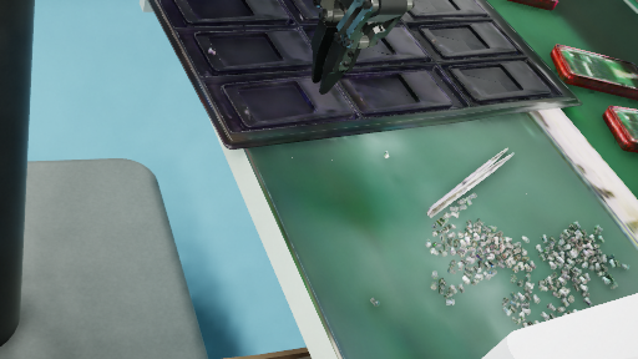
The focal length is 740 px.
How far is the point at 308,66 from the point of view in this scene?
2.291ft

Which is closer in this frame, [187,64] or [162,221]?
[187,64]

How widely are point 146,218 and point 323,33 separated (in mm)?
636

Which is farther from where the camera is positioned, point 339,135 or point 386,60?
point 386,60

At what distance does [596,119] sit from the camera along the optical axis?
0.837 meters

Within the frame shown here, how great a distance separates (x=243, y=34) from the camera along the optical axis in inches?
27.67

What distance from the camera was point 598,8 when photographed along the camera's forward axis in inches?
41.51

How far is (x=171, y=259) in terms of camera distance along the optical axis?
43.63 inches

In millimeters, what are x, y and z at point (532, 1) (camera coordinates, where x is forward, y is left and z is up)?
(981, -283, 235)

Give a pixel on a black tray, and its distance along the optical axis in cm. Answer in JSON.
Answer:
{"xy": [303, 132], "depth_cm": 62.7}

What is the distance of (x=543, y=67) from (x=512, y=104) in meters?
0.102

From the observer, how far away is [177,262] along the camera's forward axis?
111.1cm

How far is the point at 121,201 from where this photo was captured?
1158mm

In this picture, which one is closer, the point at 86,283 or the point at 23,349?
the point at 23,349

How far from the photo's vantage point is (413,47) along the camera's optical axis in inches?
30.56

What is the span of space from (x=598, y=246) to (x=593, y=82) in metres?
0.292

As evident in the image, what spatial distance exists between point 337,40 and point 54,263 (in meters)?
0.646

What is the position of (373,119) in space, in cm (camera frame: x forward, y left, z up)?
(66.9, -4.9, 5.5)
